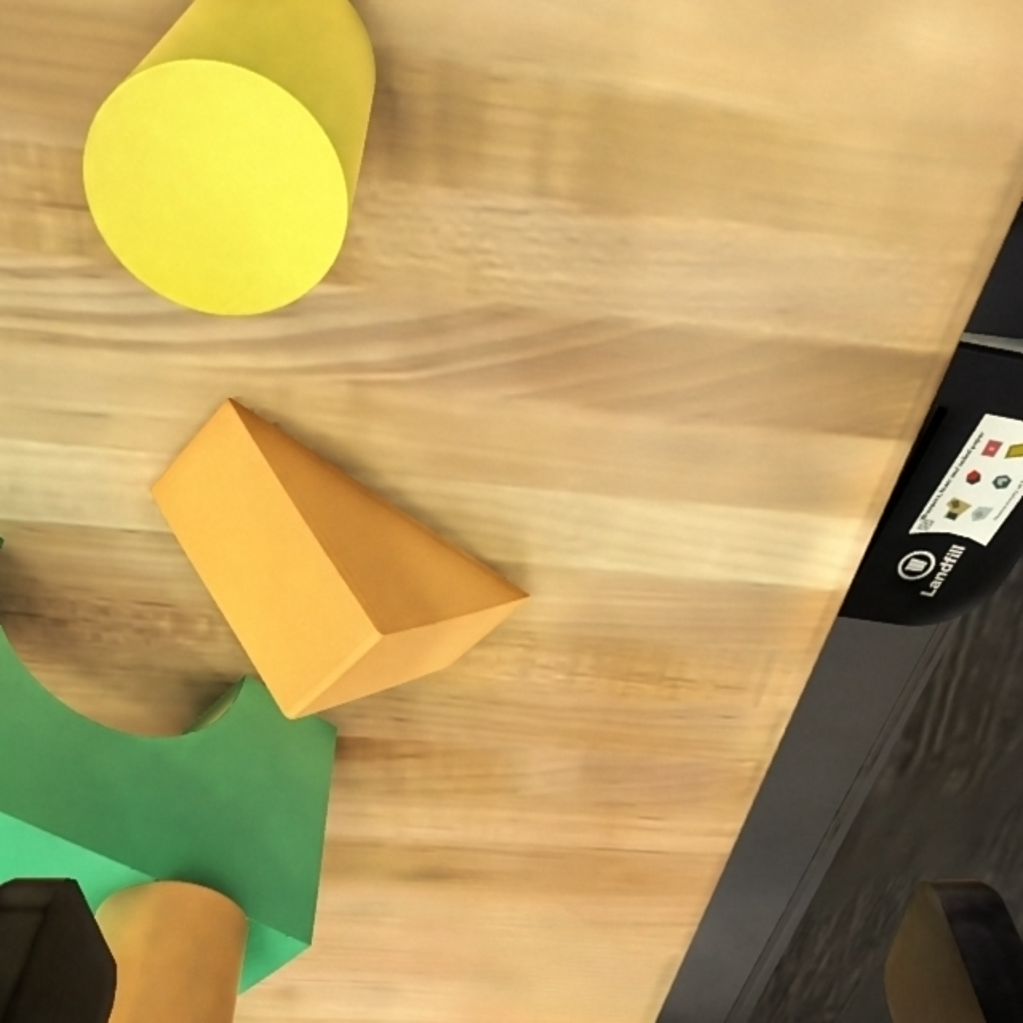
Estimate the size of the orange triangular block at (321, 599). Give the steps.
True span ≈ 9.2 cm
Edges: (151, 486), (432, 672)
Apparent span = √((432 - 151)² + (672 - 486)²) = 337 px
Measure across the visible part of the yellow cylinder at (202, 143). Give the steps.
True span ≈ 3.8 cm
Edges: (91, 124), (359, 171)
Apparent span = √((359 - 91)² + (171 - 124)²) = 272 px
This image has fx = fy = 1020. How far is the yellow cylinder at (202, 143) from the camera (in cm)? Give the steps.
Depth = focal length × true span / apparent span = 1020 × 3.8 / 272 = 14.2 cm
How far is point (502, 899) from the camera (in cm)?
39.3
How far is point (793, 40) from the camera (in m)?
0.210
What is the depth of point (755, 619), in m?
0.309
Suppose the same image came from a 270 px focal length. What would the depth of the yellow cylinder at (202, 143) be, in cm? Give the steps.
Depth = focal length × true span / apparent span = 270 × 3.8 / 272 = 3.8 cm
